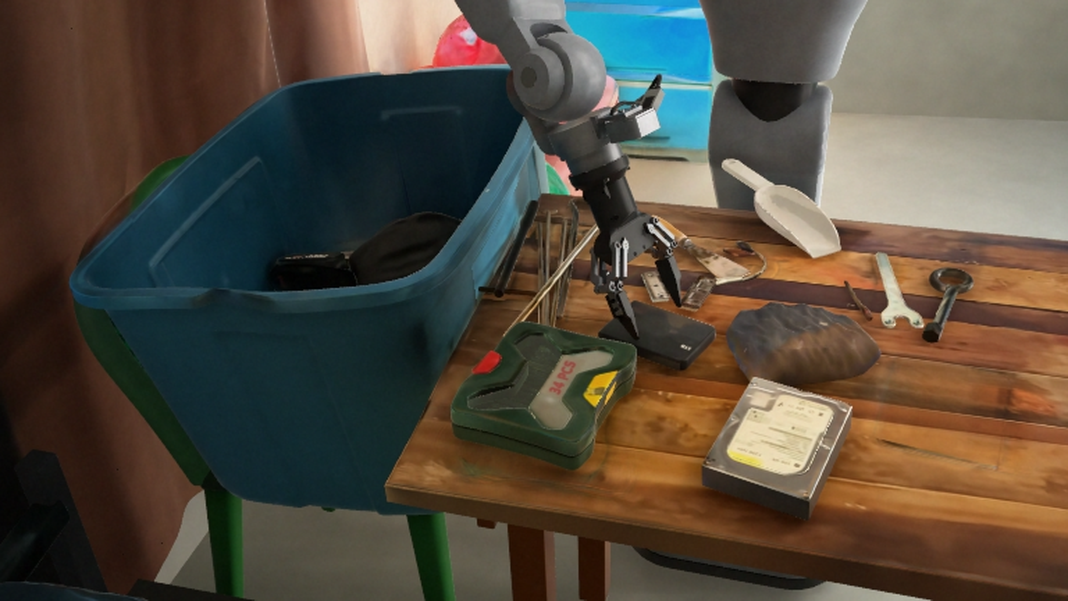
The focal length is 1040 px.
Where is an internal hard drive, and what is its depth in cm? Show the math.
Location: (794, 447)
Opposite edges: (724, 427), (834, 464)
Size in pixels = √((834 - 724)² + (464 - 427)²) = 116 px
Real size ≈ 10.9 cm
Depth = focal length · real size / size in pixels = 1040 · 10.9 / 116 = 97.7 cm
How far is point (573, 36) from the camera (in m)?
1.099
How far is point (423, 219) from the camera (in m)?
1.680
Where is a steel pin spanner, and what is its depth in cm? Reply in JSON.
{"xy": [894, 292], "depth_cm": 125.7}
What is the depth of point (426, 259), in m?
1.680
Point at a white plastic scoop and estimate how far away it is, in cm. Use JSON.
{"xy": [780, 199], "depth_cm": 144.0}
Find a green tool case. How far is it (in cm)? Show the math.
Location: (536, 383)
Opposite edges: (472, 371), (610, 410)
Size in pixels = √((610 - 472)² + (410 - 371)²) = 143 px
Real size ≈ 15.0 cm
Depth = focal length · real size / size in pixels = 1040 · 15.0 / 143 = 109.1 cm
